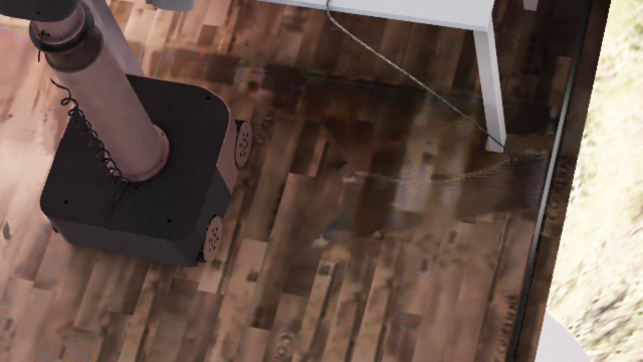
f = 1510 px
Query: what is distance of the spot at (243,223) to the camera
I need it in m. No need to be exact. Digits only.
Result: 4.5
Query: Give me the depth of the spot at (516,102). I need it in m. No need to be exact. Digits only.
Result: 4.5
Query: I'd like to know the distance between the spot at (162,160) and the spot at (262,206). I need it in m. No need to be exact. Digits only.
Result: 0.4
Query: please estimate depth for the spot at (262,206)
I need it in m. No need to be exact. Digits only.
Result: 4.5
Query: If I drew a straight line from the spot at (172,117) to the spot at (257,148), how long would it be (m)? No need to be exact. Digits only.
Result: 0.3
Query: What distance is the spot at (172,117) from the camera at (m)? No need to be exact. Digits only.
Result: 4.4
Query: Where along the depth axis is the spot at (162,160), counting from the camera (m)? No need to be exact. Digits only.
Result: 4.3
